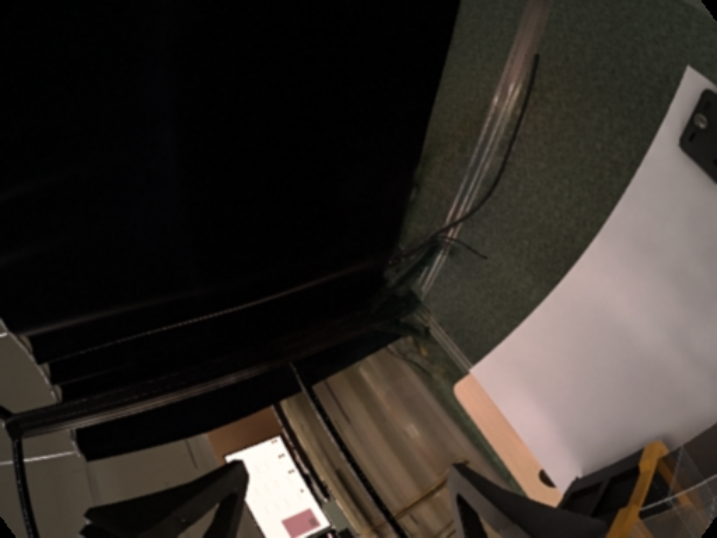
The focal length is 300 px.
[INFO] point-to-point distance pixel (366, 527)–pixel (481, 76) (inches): 74.6
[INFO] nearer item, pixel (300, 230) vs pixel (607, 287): pixel (607, 287)
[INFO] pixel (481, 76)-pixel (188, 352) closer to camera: pixel (481, 76)
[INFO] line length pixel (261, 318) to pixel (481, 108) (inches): 45.6
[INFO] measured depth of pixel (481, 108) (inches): 33.9
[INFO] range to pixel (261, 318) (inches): 46.8
